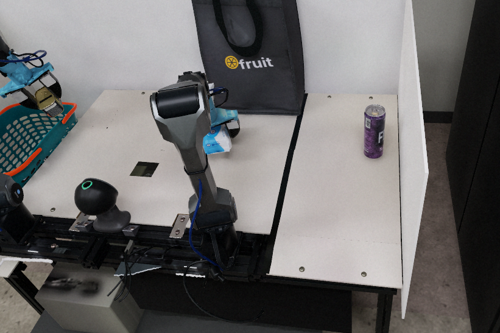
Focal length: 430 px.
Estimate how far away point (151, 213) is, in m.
1.15
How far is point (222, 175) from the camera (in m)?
1.23
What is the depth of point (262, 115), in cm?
142.2
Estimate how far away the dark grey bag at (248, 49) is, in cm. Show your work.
Real size ≈ 32.1 cm
Endpoints: (200, 53), (302, 46)
Size in pixels = √((302 - 200)² + (53 - 46)²) = 102 px
Distance from the camera = focal length × real size / size in pixels = 430 × 32.1 / 102 = 135.3 cm
